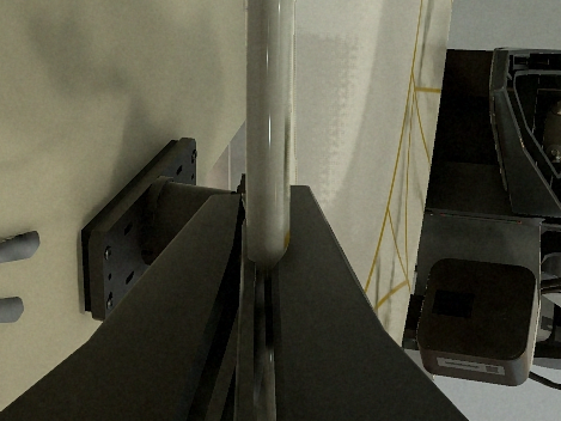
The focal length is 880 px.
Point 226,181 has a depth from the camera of 125.5 centimeters.
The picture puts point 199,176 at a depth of 85.3 centimeters.
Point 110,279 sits 61.0 centimeters from the camera.
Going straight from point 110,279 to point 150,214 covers 6.4 centimeters.
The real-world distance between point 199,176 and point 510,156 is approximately 56.8 centimeters.
